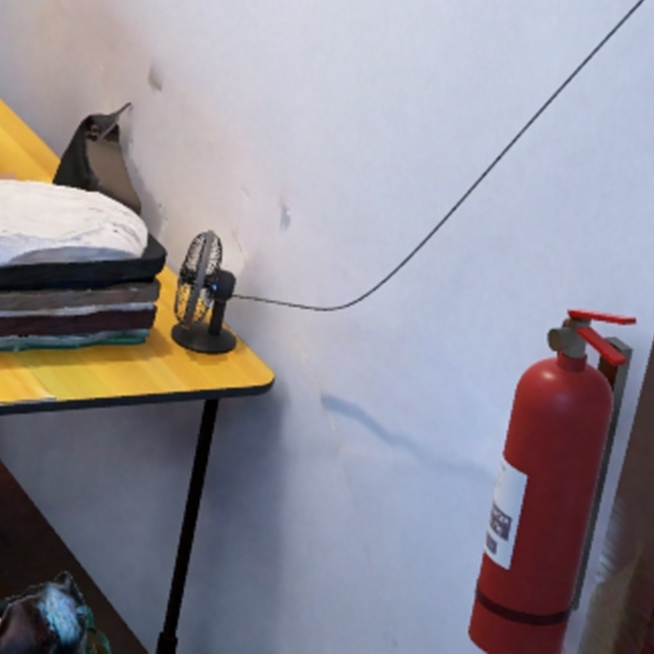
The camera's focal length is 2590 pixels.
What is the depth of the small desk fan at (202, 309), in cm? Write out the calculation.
Actual span ≈ 20.4 cm
Endpoints: (202, 232), (202, 353)
Apparent span = 353 − 232 = 121 px
Distance from the camera = focal length × actual span / apparent span = 2590 × 20.4 / 121 = 436.7 cm
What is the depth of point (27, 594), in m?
3.828
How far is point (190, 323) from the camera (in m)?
4.246
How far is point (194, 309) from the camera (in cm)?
421.8
